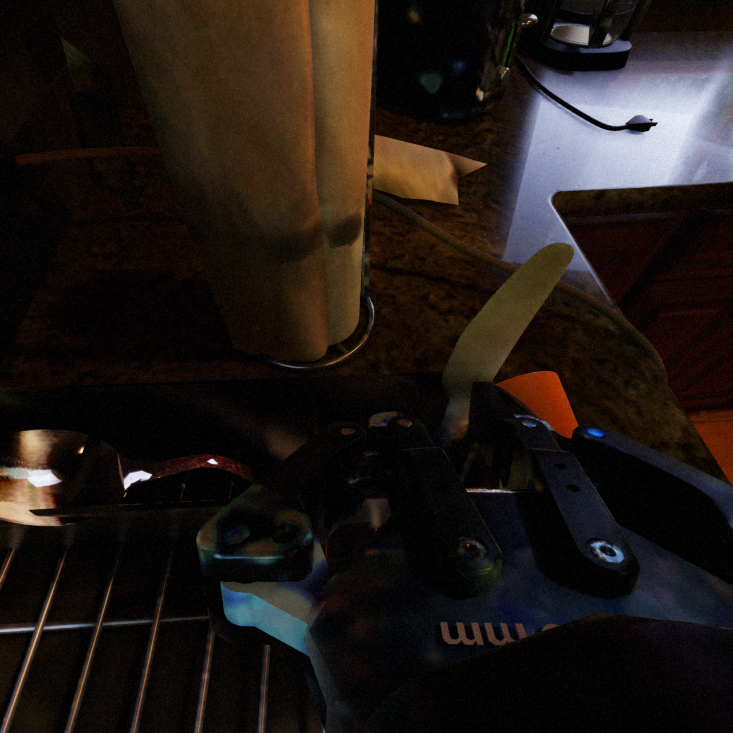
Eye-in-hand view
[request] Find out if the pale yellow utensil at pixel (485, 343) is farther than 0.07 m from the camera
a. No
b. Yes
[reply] b.
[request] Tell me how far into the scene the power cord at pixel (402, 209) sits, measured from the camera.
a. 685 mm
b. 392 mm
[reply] b.
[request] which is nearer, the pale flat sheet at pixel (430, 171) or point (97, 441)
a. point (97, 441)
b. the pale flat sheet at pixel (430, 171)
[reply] a.
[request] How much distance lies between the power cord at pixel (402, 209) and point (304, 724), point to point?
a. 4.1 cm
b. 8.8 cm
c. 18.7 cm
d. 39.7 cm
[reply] d.
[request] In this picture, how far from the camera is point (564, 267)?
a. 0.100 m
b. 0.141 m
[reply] b.
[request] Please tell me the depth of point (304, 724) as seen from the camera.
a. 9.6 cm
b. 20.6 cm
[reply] b.
